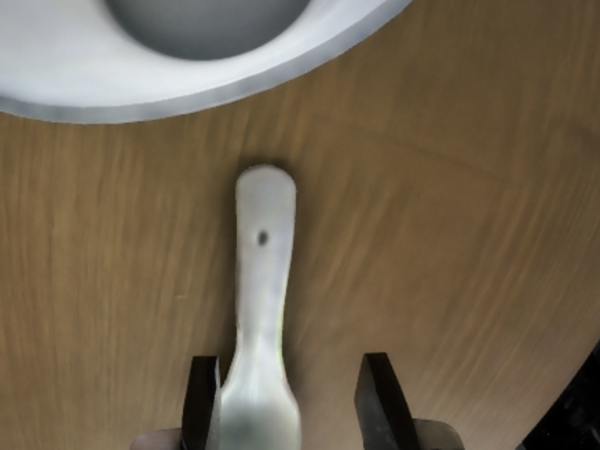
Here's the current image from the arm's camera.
Of the point at column 109, row 430 and the point at column 447, row 179, the more remote from the camera is the point at column 109, row 430.
Measured from the camera, the point at column 120, row 24 is 9.4 cm away.
A straight line from the point at column 251, row 289 to the point at column 120, row 24 would be 8.9 cm long.
The point at column 545, row 296 sits 16.2 cm from the camera.
The estimated distance from the point at column 447, row 179 to the point at column 369, row 329 is 6.5 cm.
Of the point at column 369, row 329 and the point at column 251, row 289, the one with the larger depth is the point at column 369, row 329.
The distance from the camera to the point at column 527, row 300 is 16.1 cm.
From the point at column 545, row 296 to the point at column 527, row 300 it is 1.1 cm.
